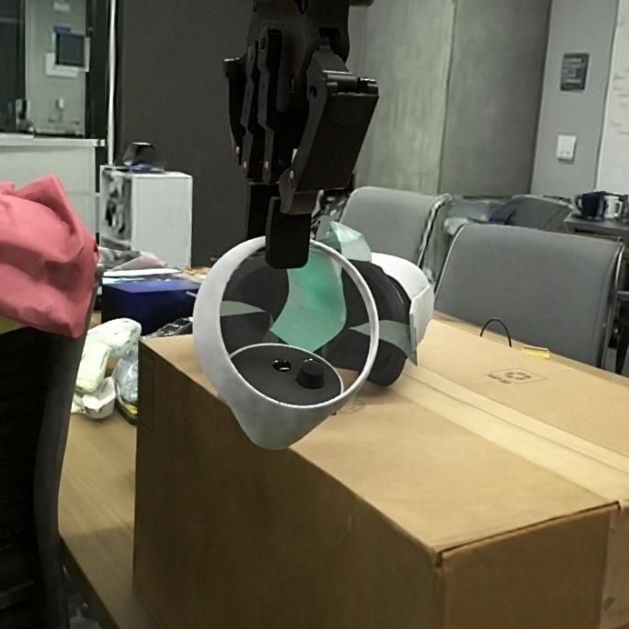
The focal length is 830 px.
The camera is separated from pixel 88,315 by 0.809 m.
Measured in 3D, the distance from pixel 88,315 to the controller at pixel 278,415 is 0.447 m.
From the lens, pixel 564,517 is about 0.484 m away.
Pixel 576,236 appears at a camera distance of 2.100 m.
